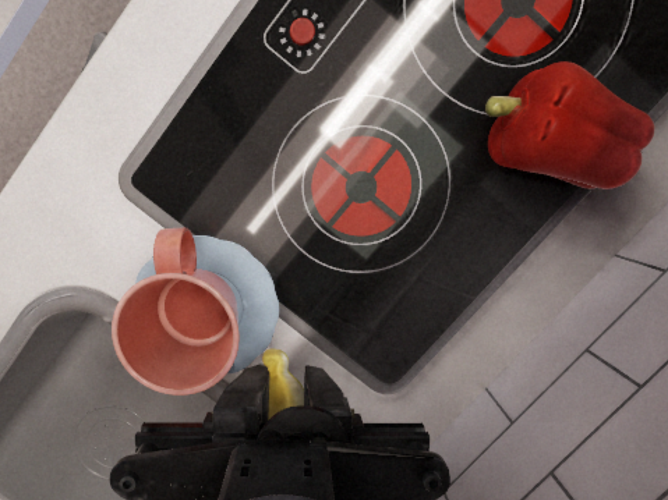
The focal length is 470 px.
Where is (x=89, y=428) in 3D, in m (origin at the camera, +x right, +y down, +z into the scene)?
(-0.179, 0.131, 0.332)

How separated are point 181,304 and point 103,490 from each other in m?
0.203

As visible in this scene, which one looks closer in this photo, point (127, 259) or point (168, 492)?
point (168, 492)

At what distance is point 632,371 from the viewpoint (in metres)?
0.203

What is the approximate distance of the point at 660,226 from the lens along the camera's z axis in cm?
25.0

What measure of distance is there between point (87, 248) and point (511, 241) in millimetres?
226

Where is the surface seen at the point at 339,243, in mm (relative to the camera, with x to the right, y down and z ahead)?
(3, -4, 249)

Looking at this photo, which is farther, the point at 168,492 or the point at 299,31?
the point at 299,31

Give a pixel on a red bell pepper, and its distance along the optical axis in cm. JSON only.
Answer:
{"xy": [544, 134], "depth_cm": 19.8}

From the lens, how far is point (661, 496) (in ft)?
0.528

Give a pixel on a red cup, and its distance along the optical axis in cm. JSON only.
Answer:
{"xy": [166, 353], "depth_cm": 23.5}

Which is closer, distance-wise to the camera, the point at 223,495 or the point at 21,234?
the point at 223,495

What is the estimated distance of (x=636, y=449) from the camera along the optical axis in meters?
0.179

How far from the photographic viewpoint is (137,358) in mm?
217

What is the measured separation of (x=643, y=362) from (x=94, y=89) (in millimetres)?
281

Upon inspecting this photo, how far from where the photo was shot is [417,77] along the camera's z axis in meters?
0.236

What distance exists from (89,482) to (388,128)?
13.06 inches

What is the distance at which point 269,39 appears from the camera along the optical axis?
0.750 feet

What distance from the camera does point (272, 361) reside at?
19.4cm
